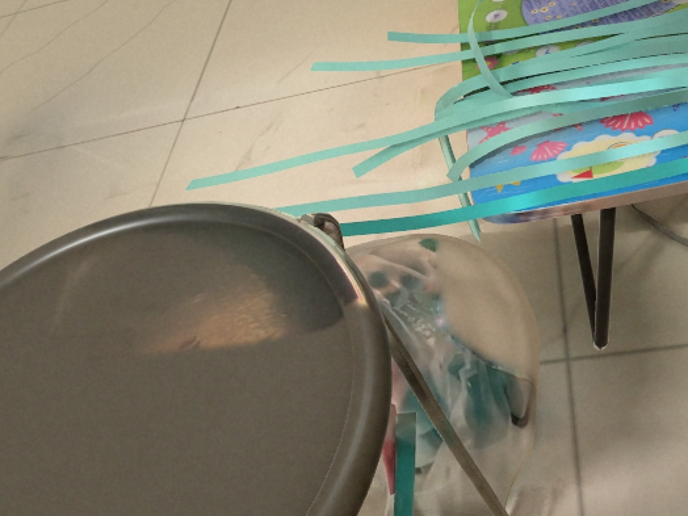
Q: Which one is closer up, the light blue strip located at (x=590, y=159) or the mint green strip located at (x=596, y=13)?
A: The light blue strip.
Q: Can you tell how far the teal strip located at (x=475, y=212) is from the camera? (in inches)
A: 24.8in.
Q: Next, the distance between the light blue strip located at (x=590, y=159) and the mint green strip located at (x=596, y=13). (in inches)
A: 7.8in.
